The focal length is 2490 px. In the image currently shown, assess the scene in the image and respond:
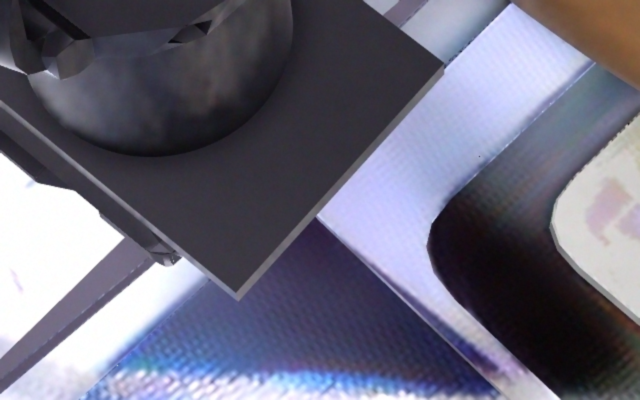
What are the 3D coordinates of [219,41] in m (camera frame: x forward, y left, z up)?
(0.468, 0.019, 0.030)

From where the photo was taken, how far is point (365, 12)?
0.517m

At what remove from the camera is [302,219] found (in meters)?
0.502

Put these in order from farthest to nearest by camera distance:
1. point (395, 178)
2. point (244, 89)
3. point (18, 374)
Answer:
1. point (395, 178)
2. point (18, 374)
3. point (244, 89)

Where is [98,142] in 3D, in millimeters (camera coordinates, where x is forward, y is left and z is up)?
(507, 45, 12)

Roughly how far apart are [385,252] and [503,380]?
0.047 m

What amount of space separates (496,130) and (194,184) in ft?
0.630

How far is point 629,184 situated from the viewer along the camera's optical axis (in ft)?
2.216

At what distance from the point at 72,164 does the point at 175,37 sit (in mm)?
68

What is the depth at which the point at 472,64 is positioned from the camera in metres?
0.690

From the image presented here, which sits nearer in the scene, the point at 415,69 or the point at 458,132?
the point at 415,69

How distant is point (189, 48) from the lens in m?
0.463

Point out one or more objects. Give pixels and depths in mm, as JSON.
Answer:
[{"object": "dark grey tweezers", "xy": [25, 350], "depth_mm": 586}]

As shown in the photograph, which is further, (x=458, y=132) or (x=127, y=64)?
(x=458, y=132)

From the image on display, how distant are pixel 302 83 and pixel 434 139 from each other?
6.74 inches

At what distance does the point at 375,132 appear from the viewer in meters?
0.508

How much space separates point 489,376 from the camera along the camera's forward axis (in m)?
0.653

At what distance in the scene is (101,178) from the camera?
0.508 metres
